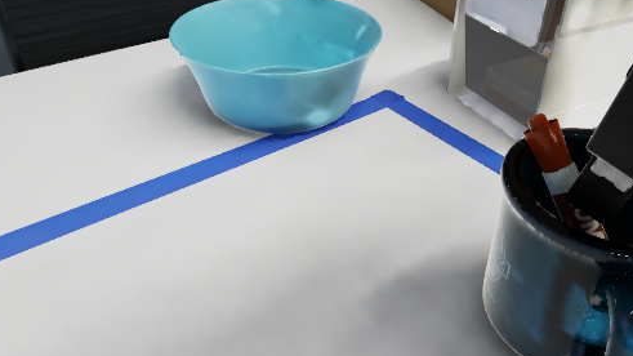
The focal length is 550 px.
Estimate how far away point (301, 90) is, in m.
0.417
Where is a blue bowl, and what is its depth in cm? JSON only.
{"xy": [243, 41], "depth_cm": 53.0}
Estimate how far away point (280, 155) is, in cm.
43.1
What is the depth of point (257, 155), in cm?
42.9
